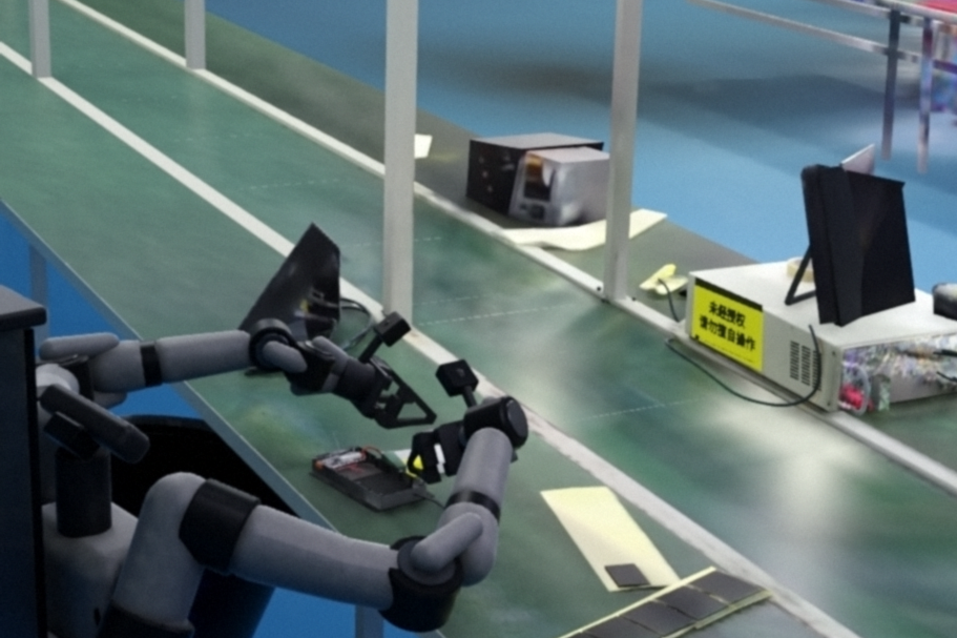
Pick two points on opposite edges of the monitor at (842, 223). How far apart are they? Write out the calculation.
Real size: about 25.2 cm
Endpoints: (837, 165), (852, 322)
Apparent size = sqrt((852 - 837)^2 + (322 - 165)^2) = 158 px
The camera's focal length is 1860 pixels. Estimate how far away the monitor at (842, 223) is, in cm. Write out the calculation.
Depth = focal length * real size / apparent size = 1860 * 25.2 / 158 = 296.7 cm
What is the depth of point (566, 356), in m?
3.158
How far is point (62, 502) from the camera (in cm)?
203.7
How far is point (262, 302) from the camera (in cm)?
302.3
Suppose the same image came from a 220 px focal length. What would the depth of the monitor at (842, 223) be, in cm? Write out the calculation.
Depth = focal length * real size / apparent size = 220 * 25.2 / 158 = 35.1 cm
